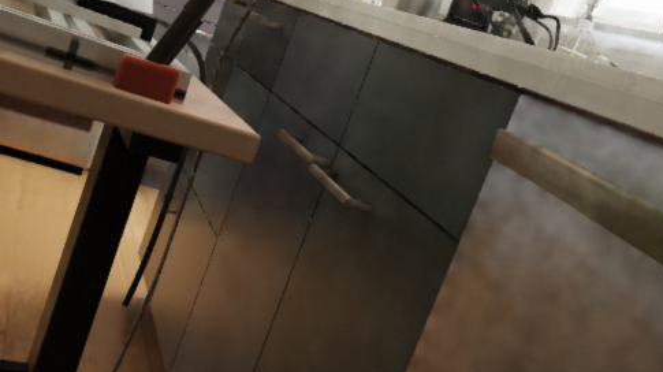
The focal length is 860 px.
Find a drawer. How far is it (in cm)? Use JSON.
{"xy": [252, 55], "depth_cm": 179.4}
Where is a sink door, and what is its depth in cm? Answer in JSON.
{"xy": [282, 192], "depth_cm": 136.9}
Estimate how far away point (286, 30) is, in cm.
161.0
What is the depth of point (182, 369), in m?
1.605
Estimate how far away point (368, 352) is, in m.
0.948
